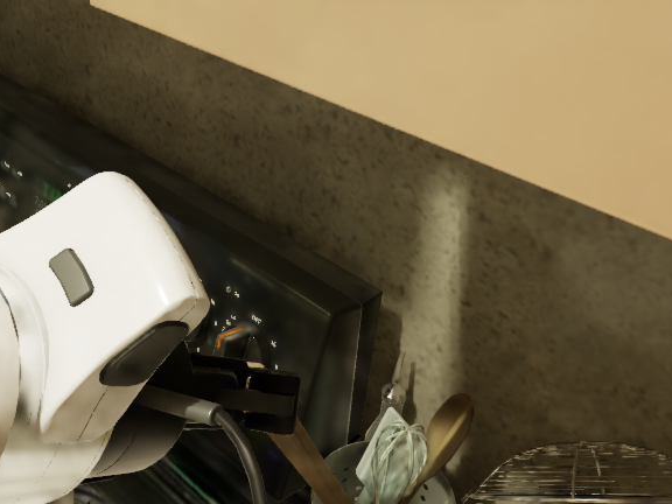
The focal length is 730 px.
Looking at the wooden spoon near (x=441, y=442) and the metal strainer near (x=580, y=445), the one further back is the wooden spoon.
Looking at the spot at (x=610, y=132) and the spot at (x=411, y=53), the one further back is the spot at (x=411, y=53).
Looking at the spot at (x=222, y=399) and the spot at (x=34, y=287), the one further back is the spot at (x=222, y=399).
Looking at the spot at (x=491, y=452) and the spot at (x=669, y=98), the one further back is the spot at (x=491, y=452).
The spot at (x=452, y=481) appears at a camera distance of 0.665 m.
